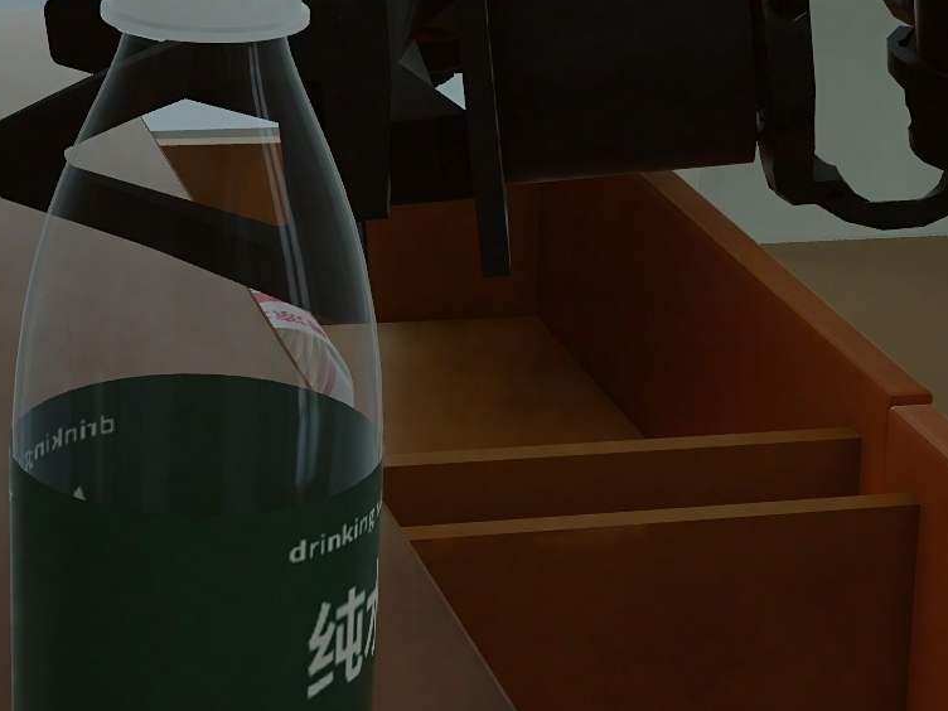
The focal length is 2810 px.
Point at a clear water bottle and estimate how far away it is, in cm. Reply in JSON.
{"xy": [164, 226], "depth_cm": 43.6}
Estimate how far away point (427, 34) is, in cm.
104.1
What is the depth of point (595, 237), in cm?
125.5
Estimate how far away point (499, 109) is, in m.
0.577
